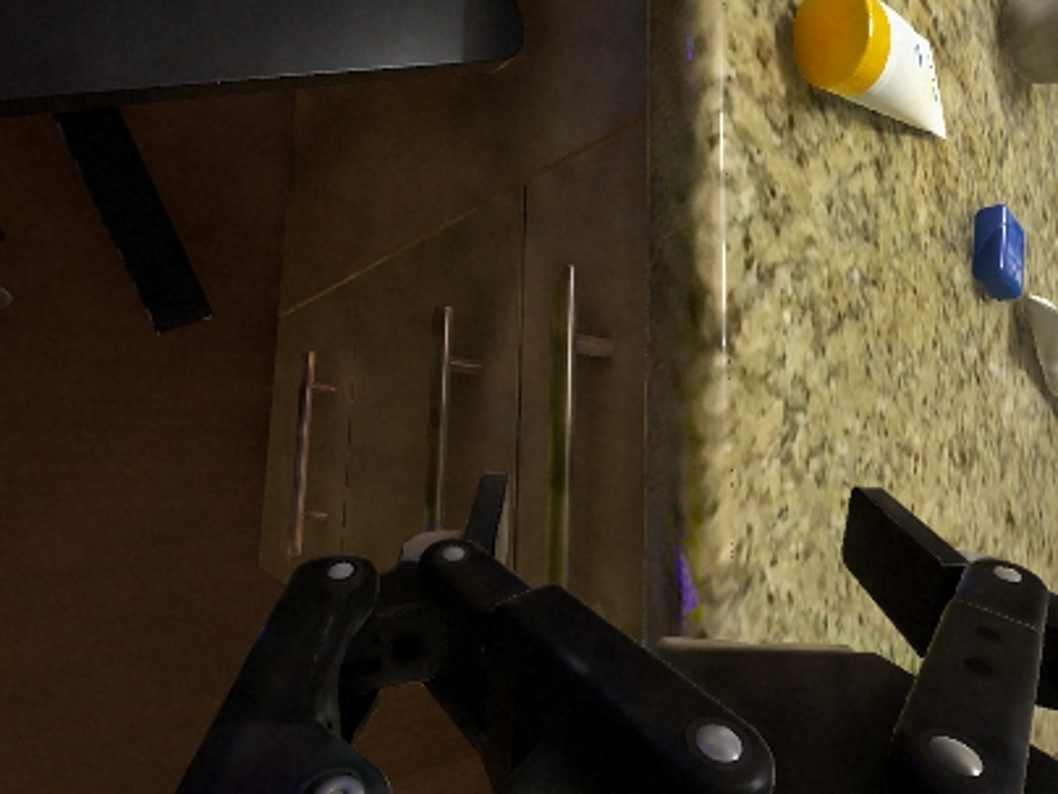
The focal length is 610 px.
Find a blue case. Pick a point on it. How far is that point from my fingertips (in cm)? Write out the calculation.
Where the fingertips would meet: pixel (668, 489), depth ≈ 16.9 cm
Blue case: pixel (996, 242), depth ≈ 37.5 cm
Ahead = object depth − fingertip depth = 37.5 − 16.9 = 20.6 cm
Right of the fingertips ≈ 24.0 cm
Down from the fingertips ≈ -10.8 cm
Total distance = √(ahead² + right² + down²) = √(20.6² + 24.0² + (-10.8)²) = 33.4 cm
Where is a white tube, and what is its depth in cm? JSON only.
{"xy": [828, 56], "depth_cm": 25.8}
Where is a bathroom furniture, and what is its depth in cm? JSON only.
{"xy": [323, 449], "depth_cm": 63.3}
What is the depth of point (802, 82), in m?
0.275
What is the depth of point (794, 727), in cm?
7.7
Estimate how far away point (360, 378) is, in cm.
56.9
